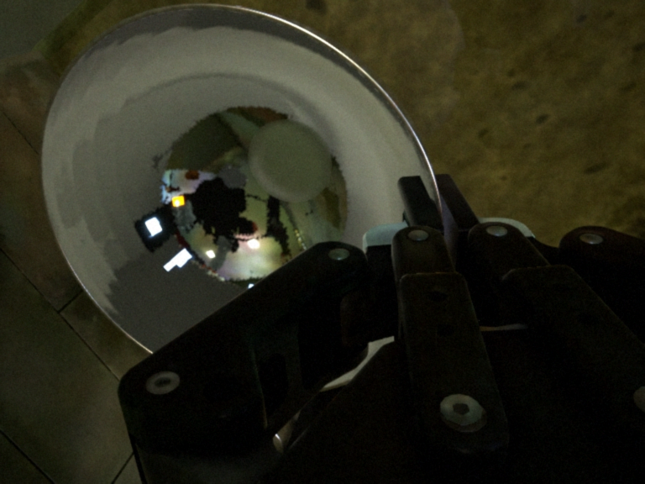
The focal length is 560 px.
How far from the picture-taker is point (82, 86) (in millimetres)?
162

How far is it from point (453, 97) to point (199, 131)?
0.371ft

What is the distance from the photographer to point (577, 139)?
0.800ft

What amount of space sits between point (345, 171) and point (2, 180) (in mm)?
147

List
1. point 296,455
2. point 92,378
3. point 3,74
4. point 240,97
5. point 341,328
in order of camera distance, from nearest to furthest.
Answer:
point 296,455 < point 341,328 < point 240,97 < point 92,378 < point 3,74

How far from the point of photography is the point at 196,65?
7.22 inches

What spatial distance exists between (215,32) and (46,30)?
0.204 metres

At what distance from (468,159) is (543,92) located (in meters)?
0.042

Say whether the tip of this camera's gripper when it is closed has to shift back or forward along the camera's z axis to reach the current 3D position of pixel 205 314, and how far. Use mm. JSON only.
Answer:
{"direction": "forward", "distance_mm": 40}

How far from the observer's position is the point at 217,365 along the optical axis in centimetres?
9.1

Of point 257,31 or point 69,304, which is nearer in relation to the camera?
point 257,31

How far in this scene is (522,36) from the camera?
23.0cm

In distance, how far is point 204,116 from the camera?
20.3cm

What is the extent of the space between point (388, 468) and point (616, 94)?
214 mm

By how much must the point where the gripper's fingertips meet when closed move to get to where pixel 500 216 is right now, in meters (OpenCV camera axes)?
(0.055, -0.001, 0.098)

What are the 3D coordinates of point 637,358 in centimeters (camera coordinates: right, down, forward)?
(4.5, 1.6, 8.0)

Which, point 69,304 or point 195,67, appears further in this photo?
point 69,304

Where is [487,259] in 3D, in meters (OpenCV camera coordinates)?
(0.034, 0.004, 0.115)

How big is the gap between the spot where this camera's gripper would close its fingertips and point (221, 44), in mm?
80

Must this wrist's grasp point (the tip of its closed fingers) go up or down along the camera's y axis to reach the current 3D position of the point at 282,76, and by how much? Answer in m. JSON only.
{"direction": "up", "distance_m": 0.045}

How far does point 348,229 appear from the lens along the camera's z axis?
21.1cm

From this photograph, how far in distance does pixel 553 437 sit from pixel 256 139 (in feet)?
0.524

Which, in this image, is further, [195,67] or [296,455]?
[195,67]

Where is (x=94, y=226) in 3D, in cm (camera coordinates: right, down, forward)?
(-7.8, -0.5, 19.2)

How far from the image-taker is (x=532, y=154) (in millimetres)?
251

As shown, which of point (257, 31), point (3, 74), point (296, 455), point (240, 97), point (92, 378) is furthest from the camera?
point (3, 74)

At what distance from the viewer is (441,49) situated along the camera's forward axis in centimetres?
24.0
